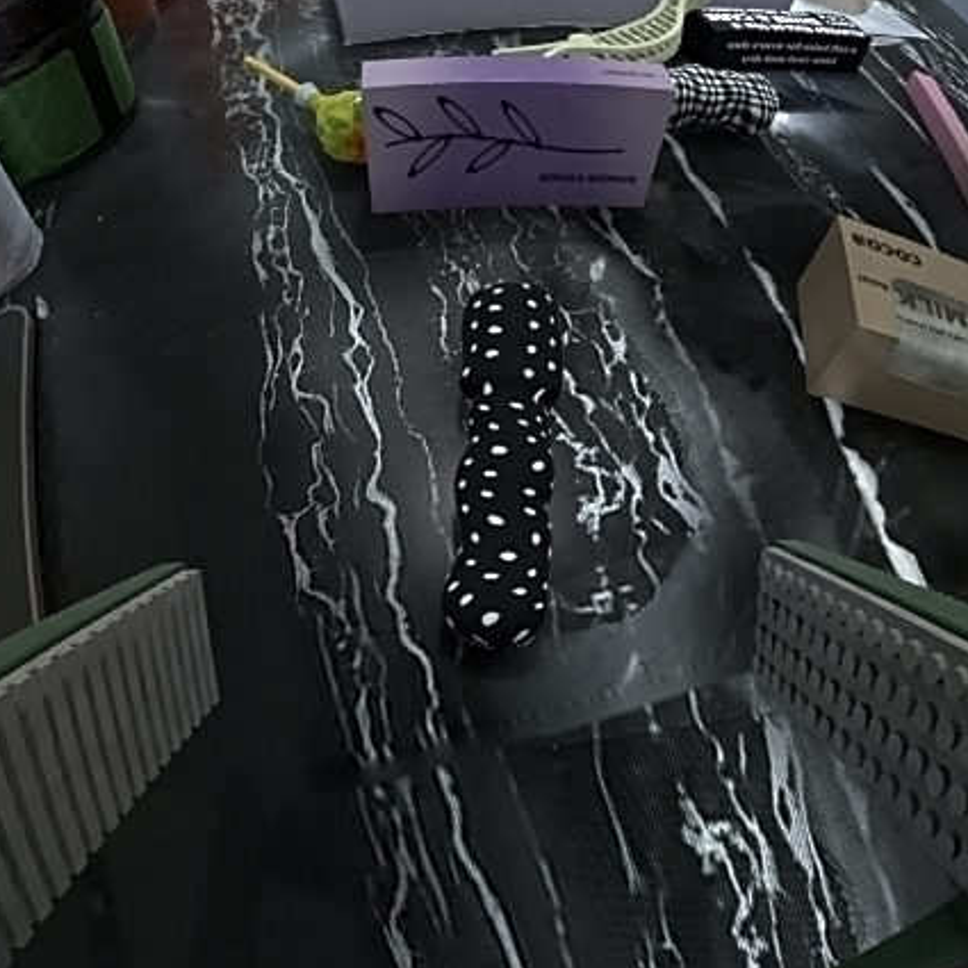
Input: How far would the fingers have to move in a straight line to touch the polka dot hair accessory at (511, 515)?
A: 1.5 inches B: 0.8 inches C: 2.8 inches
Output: A
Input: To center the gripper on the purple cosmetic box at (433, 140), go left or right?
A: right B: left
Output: B
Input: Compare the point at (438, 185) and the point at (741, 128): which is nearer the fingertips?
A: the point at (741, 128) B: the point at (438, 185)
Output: B
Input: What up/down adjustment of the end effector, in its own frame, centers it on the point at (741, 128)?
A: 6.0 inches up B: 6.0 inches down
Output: A
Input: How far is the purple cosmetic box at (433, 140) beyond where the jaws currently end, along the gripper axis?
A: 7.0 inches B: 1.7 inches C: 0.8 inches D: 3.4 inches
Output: D
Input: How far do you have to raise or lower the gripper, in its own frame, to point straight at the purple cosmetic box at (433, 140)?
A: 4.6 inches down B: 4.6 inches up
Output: B
